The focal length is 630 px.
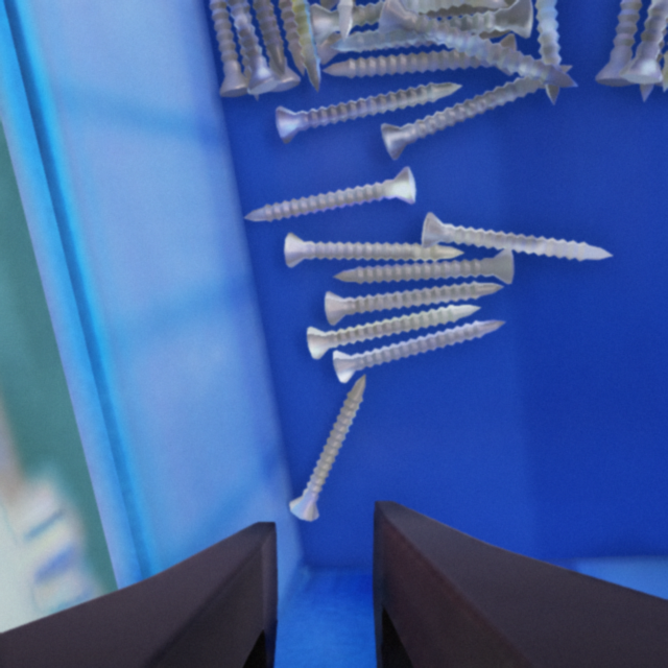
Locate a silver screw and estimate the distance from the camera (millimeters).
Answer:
(303, 511), 115 millimeters

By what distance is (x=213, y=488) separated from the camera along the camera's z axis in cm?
9.0

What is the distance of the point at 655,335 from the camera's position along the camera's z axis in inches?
3.99

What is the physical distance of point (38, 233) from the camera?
0.064 metres

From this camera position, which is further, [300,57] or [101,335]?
[300,57]

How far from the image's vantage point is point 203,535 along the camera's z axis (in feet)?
0.280

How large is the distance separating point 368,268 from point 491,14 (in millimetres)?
42

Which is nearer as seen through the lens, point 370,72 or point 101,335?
point 101,335

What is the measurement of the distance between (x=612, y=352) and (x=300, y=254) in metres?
0.054

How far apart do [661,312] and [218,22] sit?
8.5cm

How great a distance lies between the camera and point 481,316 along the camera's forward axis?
0.106 m

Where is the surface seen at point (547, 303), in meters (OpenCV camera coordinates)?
(0.035, -0.005, 0.103)

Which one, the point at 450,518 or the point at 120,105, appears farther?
the point at 450,518

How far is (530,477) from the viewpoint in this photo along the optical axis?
0.362 feet

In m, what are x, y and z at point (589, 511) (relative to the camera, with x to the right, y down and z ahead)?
(0.045, 0.031, 0.110)

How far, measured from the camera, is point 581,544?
0.365 feet

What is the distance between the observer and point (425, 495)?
115 millimetres

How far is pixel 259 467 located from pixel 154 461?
35 millimetres
